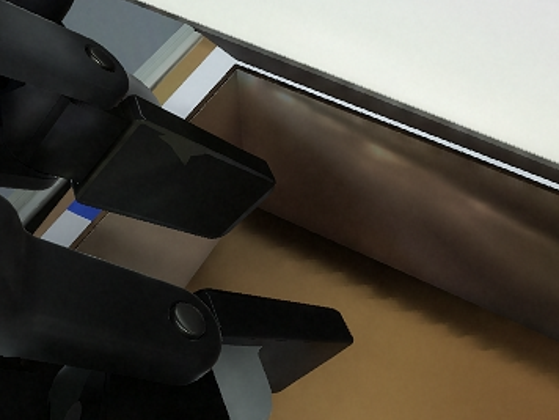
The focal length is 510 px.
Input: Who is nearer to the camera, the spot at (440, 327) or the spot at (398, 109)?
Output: That's the spot at (398, 109).
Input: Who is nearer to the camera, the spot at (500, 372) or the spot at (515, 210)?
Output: That's the spot at (515, 210).
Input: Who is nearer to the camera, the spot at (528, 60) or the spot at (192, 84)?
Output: That's the spot at (528, 60).
